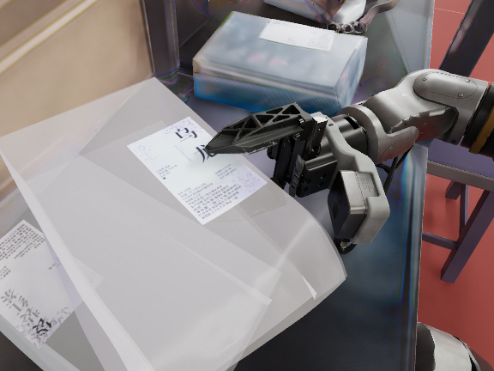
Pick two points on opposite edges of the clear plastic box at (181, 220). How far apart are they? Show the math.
Physical span ~ 16.7 cm
Endpoints: (60, 278), (270, 179)
Span in the image = sqrt((270 - 60)**2 + (278 - 179)**2) = 232 px
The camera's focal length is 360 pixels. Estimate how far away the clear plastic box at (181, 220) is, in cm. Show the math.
Depth = focal length * physical span / span in the image = 360 * 16.7 / 232 = 25.9 cm
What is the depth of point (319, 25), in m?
0.67
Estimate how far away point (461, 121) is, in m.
0.31
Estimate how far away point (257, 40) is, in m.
0.51
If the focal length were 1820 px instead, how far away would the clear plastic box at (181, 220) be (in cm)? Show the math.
Depth = focal length * physical span / span in the image = 1820 * 16.7 / 232 = 131.0 cm
